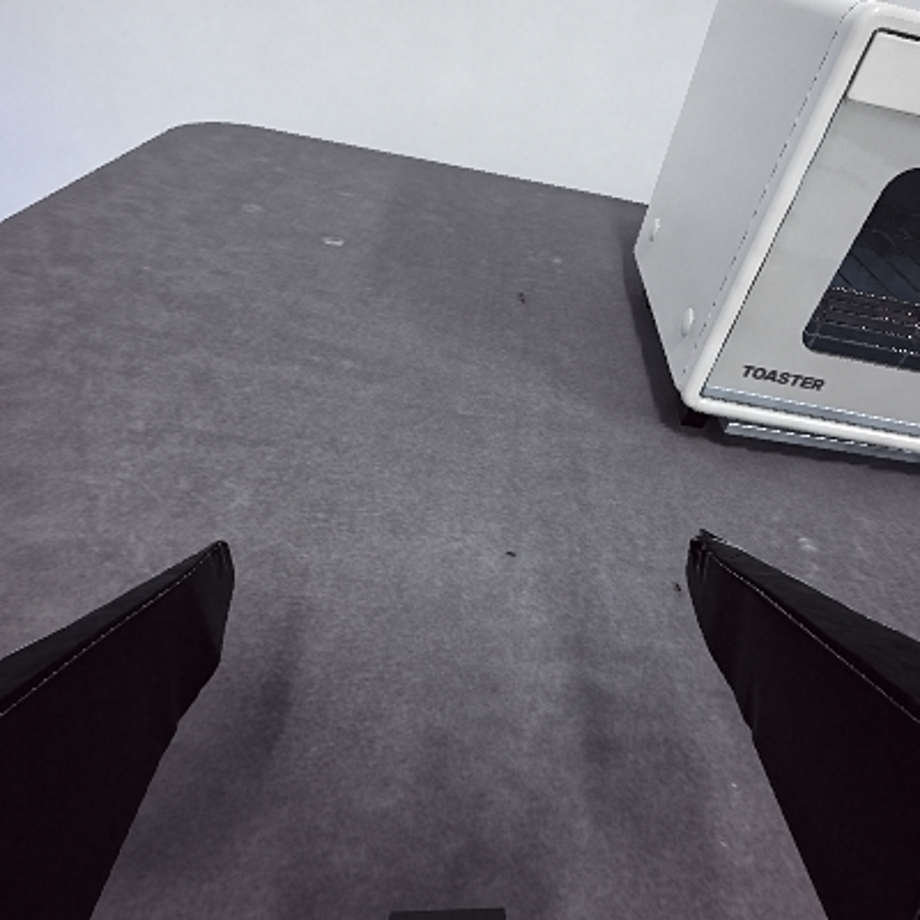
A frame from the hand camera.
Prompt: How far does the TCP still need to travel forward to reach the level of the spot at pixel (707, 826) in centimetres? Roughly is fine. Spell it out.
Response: Two centimetres.

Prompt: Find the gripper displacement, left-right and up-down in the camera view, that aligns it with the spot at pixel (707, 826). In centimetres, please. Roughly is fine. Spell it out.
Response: Right: seven centimetres, down: eleven centimetres.

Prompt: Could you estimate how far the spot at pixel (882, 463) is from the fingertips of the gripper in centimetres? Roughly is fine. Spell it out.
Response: Thirty-four centimetres.

